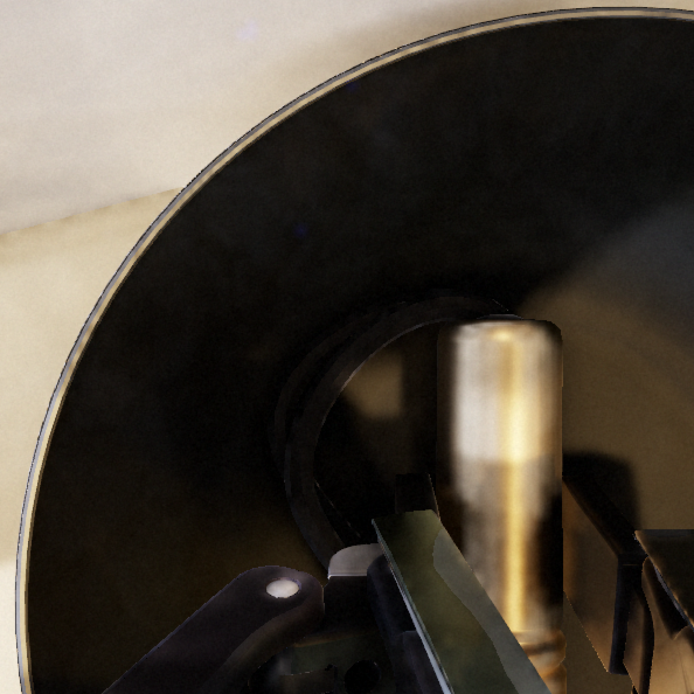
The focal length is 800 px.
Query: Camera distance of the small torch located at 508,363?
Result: About 14.9 centimetres.
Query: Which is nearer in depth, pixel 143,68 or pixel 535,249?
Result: Pixel 143,68.
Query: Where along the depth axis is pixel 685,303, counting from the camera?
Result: About 17.3 centimetres.
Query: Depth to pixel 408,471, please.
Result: About 17.7 centimetres.
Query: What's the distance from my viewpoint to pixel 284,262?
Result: About 15.3 centimetres.
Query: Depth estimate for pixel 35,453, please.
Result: About 11.5 centimetres.
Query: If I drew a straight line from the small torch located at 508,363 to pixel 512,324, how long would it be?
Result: About 0.8 centimetres.
